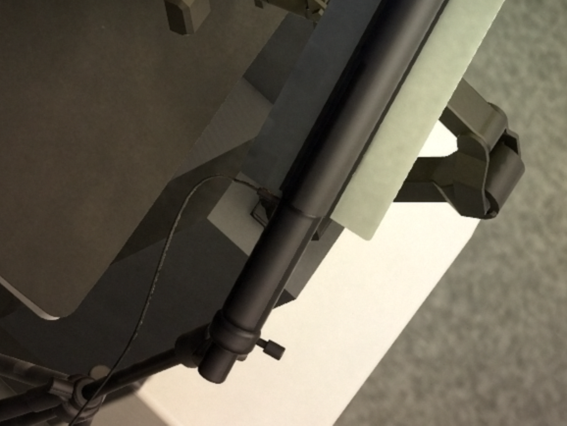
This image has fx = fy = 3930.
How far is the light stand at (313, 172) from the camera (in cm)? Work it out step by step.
Physical size ≈ 14.5 cm
Edge pixels: (255, 138), (385, 215)
Size in the image = √((385 − 255)² + (215 − 138)²) = 151 px
Distance = focal length × physical size / size in the image = 3930 × 14.5 / 151 = 377.4 cm
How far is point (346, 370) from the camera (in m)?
5.125
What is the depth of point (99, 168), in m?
4.356
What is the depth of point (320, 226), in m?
4.384
